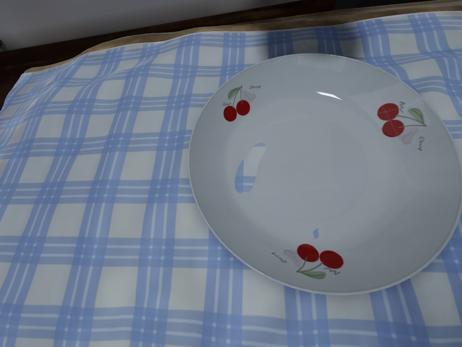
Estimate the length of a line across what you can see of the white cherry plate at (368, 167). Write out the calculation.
True size ≈ 19.2 cm
Opposite edges: (324, 53), (324, 294)
Size in the image = 294 − 53 = 241 px
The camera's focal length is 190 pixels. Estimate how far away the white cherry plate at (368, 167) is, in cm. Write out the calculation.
Depth = focal length × true size ÷ size in the image = 190 × 19.2 ÷ 241 = 15.1 cm
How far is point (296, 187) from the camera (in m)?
0.16
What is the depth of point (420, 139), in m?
0.14
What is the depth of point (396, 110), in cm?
15.6
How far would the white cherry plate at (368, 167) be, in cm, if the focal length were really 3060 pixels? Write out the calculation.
Depth = focal length × true size ÷ size in the image = 3060 × 19.2 ÷ 241 = 243.8 cm
